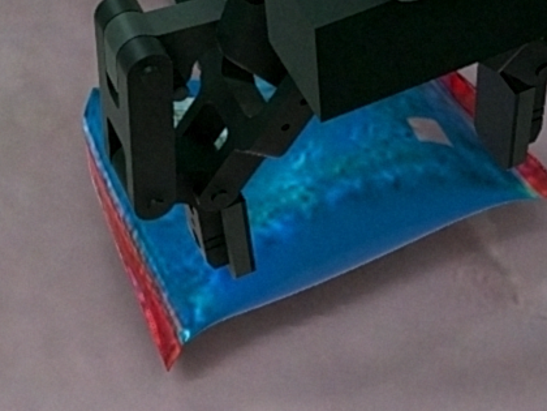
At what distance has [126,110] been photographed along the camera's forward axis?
336mm

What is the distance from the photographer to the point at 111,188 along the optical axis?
534 millimetres

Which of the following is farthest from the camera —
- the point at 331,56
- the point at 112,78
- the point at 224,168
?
the point at 224,168

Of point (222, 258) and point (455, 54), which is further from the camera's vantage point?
point (222, 258)

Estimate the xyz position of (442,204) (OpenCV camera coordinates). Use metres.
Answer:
(0.065, 0.000, 0.526)

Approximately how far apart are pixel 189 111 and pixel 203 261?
0.138 m

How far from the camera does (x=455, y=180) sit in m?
0.526

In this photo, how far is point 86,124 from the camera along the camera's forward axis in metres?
0.547

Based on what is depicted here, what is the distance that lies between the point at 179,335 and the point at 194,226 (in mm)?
122

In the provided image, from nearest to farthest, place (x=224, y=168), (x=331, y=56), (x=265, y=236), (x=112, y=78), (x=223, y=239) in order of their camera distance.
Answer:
(x=331, y=56) < (x=112, y=78) < (x=224, y=168) < (x=223, y=239) < (x=265, y=236)

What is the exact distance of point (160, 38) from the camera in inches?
13.09

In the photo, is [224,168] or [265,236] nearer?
[224,168]

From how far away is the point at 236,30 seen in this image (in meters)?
0.334

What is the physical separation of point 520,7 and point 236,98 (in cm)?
11.6

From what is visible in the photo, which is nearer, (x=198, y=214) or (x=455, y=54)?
(x=455, y=54)

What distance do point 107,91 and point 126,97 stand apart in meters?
0.021

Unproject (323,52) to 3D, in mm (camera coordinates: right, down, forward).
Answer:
(9, -28, 249)

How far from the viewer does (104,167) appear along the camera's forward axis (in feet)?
1.764

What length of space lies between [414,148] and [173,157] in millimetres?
188

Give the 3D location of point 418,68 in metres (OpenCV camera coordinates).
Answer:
(0.028, -0.026, 0.264)

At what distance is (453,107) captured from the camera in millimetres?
554

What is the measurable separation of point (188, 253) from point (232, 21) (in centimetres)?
18.9

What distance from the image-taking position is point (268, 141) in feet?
1.172
